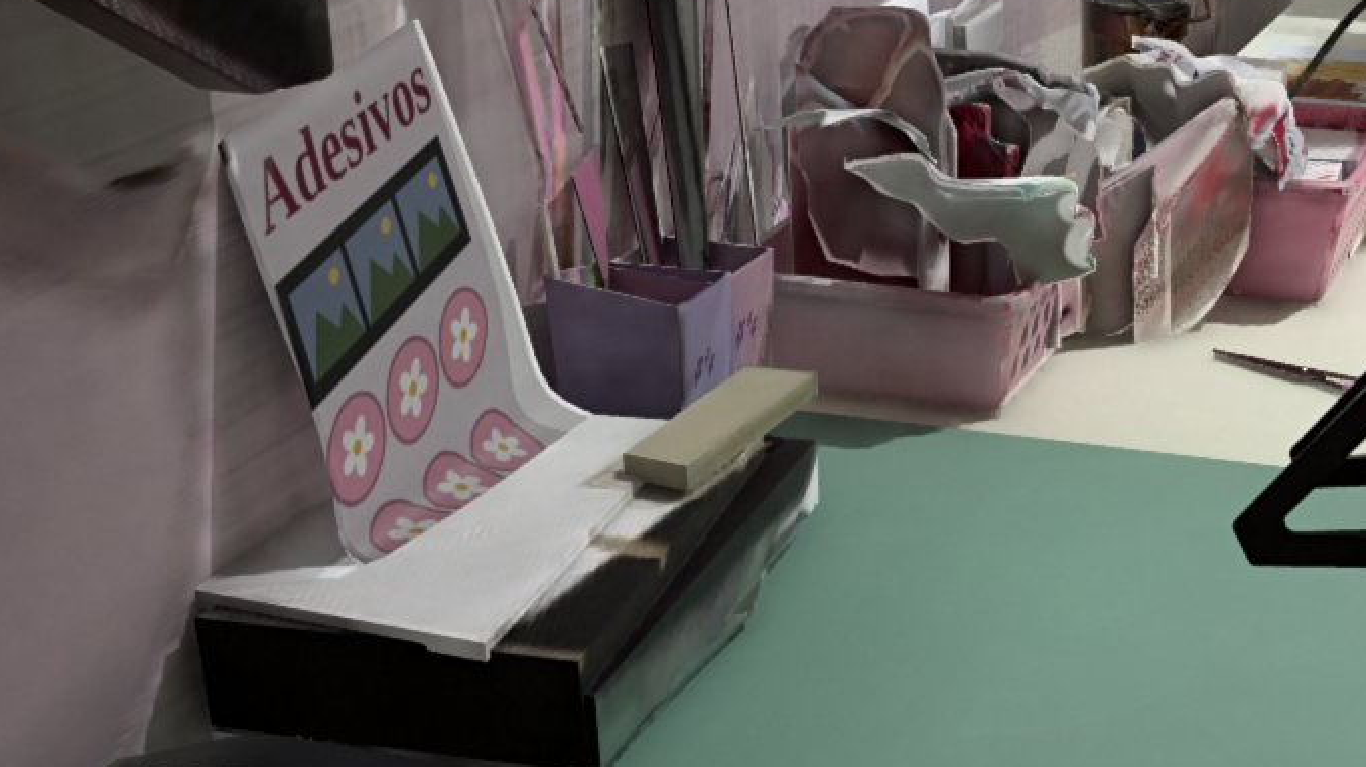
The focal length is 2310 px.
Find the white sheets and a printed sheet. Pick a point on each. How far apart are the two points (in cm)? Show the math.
White sheets: pixel (520, 538), depth ≈ 93.1 cm
Printed sheet: pixel (373, 180), depth ≈ 94.4 cm
Offset in the image plane ≈ 15.9 cm
Depth offset = 94.4 - 93.1 = 1.3 cm
Straight-line distance = √(offset in the image plane² + depth offset²) = √(15.9² + 1.3²) = 16.0 cm
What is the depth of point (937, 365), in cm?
123.3
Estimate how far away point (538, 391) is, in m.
1.042
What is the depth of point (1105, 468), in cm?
116.4
